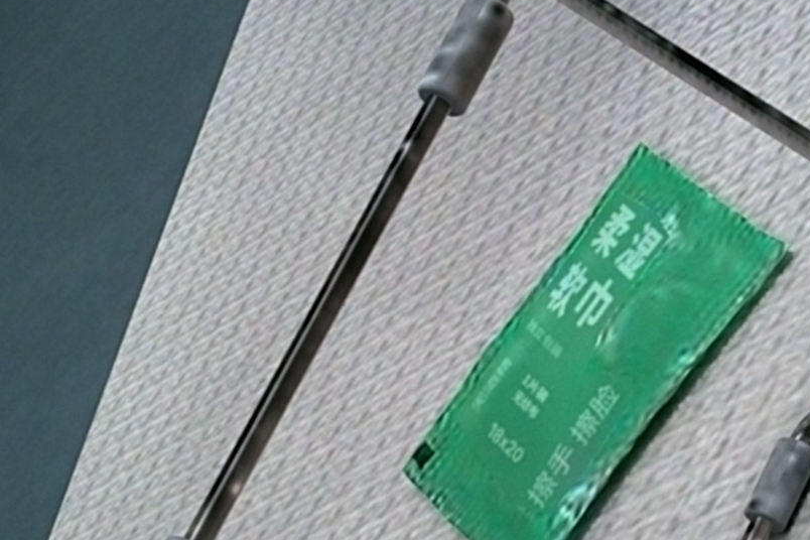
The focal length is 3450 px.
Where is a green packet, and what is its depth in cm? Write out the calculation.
Location: (635, 325)
Endpoints: (462, 533), (714, 196)
Apparent size = √((714 − 462)² + (533 − 196)²) = 421 px
True size ≈ 9.6 cm
Depth = focal length × true size ÷ apparent size = 3450 × 9.6 ÷ 421 = 78.7 cm
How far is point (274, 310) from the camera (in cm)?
95.8
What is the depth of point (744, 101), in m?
0.576
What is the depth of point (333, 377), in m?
0.903
